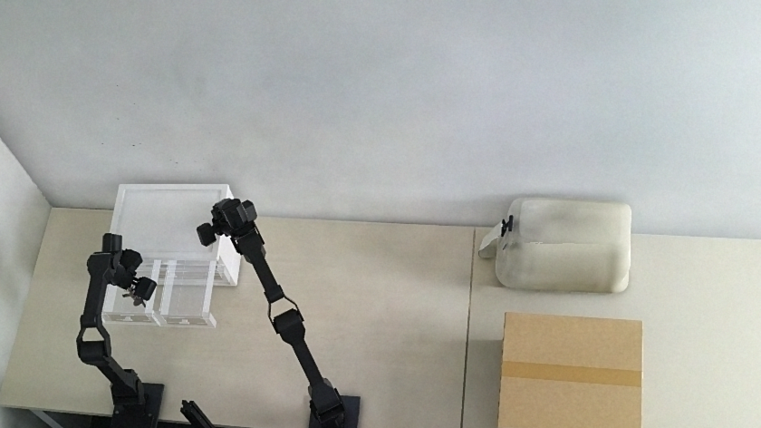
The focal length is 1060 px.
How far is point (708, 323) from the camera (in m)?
2.968
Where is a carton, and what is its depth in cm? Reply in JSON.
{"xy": [584, 360], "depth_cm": 277.8}
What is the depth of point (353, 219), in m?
3.313
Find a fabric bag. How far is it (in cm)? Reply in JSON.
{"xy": [577, 262], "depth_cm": 291.8}
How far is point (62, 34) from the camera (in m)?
2.641
